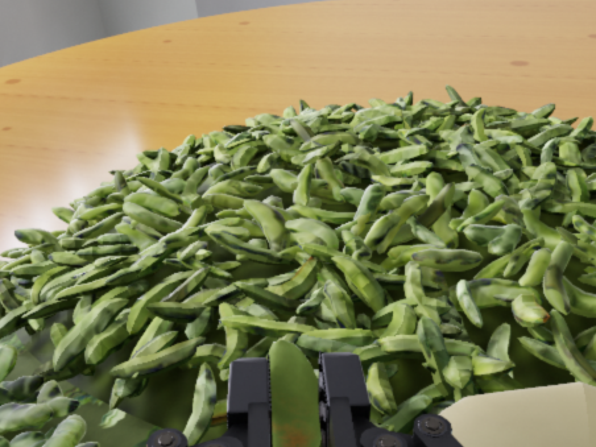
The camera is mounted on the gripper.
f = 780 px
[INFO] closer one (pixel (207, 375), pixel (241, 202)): Pixel (207, 375)
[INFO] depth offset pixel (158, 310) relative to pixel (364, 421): 25.9 centimeters
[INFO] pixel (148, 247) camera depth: 50.6 centimeters
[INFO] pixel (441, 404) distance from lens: 37.0 centimeters
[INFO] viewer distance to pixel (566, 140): 56.8 centimeters
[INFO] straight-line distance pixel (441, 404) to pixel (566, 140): 27.7 centimeters
